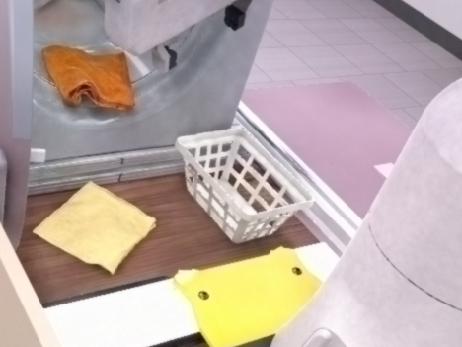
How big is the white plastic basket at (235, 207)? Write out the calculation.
True size ≈ 14.9 cm
Edge pixels: (198, 134), (279, 226)
Apparent size = √((279 − 198)² + (226 − 134)²) = 123 px
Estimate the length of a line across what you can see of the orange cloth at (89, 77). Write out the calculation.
True size ≈ 9.5 cm
Edge pixels: (47, 73), (131, 81)
Apparent size = √((131 − 47)² + (81 − 73)²) = 84 px
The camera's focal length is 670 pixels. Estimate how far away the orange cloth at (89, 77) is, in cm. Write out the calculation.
Depth = focal length × true size / apparent size = 670 × 9.5 / 84 = 75.8 cm
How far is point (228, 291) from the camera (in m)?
0.55
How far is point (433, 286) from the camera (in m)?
0.35
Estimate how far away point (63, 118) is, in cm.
71.4
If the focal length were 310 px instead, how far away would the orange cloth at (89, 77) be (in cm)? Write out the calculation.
Depth = focal length × true size / apparent size = 310 × 9.5 / 84 = 35.1 cm
